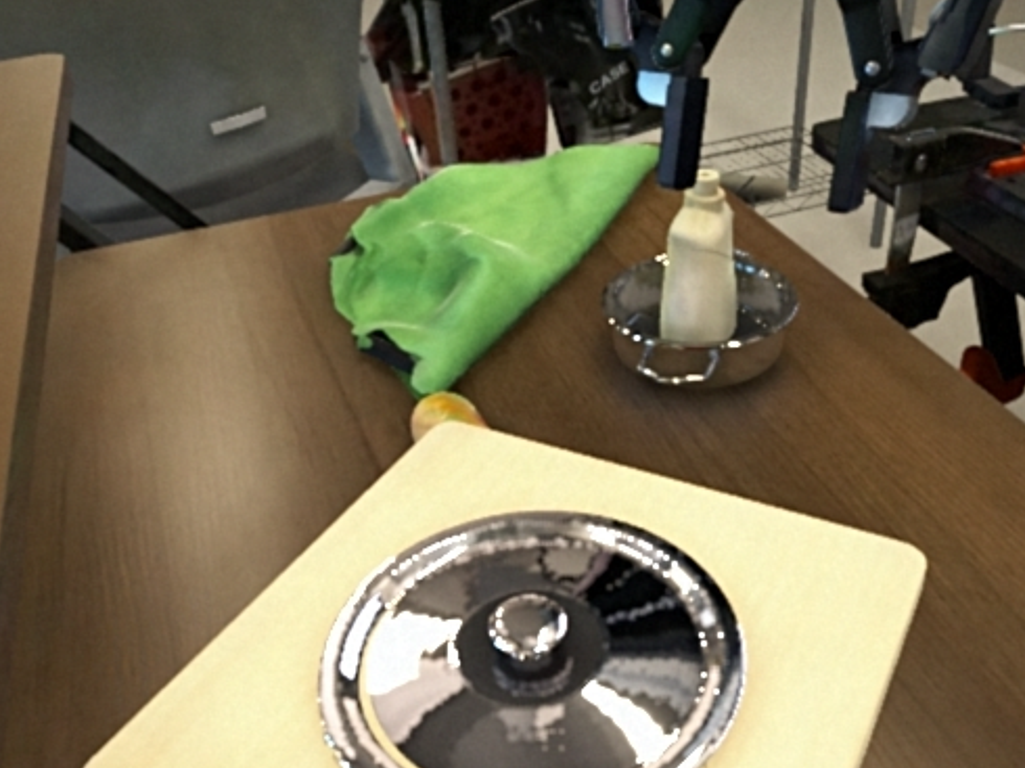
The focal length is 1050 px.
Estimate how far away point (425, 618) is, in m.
0.255
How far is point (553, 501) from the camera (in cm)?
29.1
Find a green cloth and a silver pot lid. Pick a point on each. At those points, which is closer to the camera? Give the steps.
Green cloth: at (498, 231), depth ≈ 68.9 cm
Silver pot lid: at (611, 635), depth ≈ 24.4 cm
Depths: 24.4 < 68.9
Answer: silver pot lid
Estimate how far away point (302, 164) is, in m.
1.272
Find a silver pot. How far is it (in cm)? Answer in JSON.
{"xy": [641, 344], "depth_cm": 52.2}
